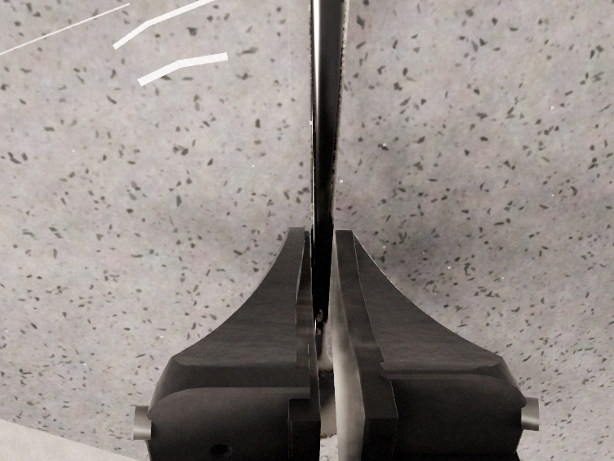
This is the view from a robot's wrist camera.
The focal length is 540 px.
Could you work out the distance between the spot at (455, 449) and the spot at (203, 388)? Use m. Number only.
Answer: 0.041
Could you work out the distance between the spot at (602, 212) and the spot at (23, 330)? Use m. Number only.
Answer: 0.204
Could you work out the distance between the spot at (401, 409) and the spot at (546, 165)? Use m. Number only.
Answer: 0.122
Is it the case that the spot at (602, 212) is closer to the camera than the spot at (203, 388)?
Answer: no
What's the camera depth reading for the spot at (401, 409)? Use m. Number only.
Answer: 0.081
